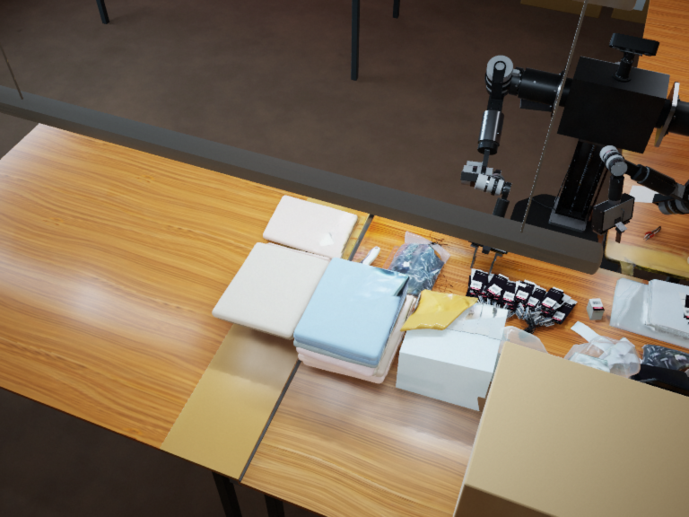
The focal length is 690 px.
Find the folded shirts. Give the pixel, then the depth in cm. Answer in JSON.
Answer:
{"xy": [333, 329], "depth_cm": 203.5}

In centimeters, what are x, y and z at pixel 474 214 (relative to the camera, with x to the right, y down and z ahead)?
(21.0, -7.2, 111.4)

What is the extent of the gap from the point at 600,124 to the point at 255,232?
1.371 meters

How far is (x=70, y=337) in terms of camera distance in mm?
2294

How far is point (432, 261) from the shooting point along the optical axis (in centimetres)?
251.0

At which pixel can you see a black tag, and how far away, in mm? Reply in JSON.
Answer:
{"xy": [476, 276], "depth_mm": 2465}

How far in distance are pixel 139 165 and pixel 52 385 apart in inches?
41.55

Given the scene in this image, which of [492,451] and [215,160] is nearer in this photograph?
[215,160]

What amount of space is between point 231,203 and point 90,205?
0.552 m

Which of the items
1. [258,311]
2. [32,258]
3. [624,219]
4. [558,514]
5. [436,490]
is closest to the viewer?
[558,514]

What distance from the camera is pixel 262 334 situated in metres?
2.304

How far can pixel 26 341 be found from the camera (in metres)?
2.282

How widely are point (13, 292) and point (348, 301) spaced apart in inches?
47.82

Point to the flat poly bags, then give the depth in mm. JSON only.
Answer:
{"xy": [630, 306], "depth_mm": 2389}

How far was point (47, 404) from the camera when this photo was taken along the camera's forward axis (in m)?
2.127

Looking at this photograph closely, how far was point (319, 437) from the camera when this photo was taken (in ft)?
6.806

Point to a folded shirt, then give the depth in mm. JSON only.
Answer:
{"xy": [304, 228], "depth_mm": 2598}

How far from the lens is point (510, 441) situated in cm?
161.3

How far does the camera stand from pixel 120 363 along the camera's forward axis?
2225 mm

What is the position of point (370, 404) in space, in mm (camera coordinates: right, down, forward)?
(83, 455, 2150)

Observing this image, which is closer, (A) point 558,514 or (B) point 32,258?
(A) point 558,514
